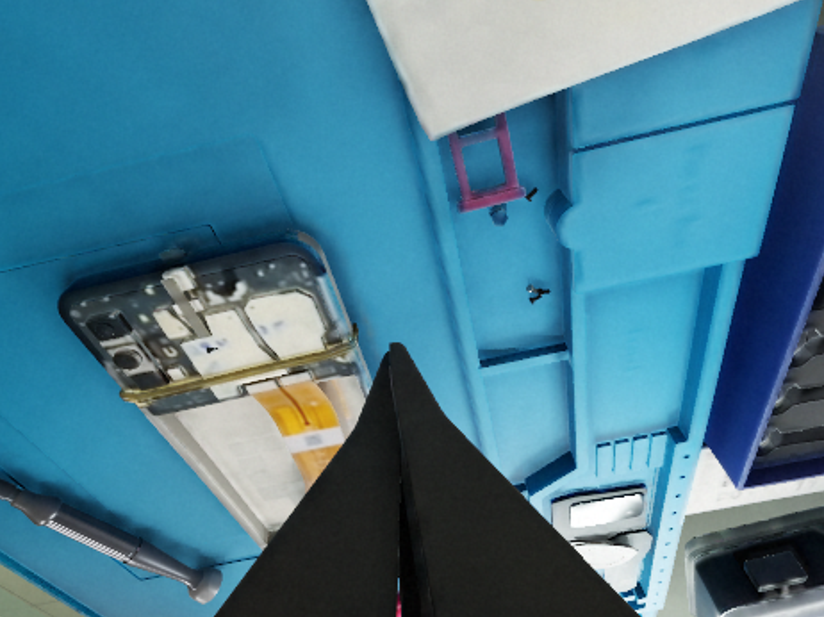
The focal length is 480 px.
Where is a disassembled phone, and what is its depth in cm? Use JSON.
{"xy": [282, 398], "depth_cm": 15.4}
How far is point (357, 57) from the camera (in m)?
0.107
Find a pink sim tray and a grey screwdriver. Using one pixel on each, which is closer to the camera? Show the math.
Pink sim tray: at (464, 204), depth ≈ 12.7 cm
Grey screwdriver: at (111, 542), depth ≈ 19.4 cm
Compare the depths: 12.7 < 19.4
Closer to the camera: pink sim tray
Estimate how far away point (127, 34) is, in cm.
10.1
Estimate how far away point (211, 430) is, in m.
0.170
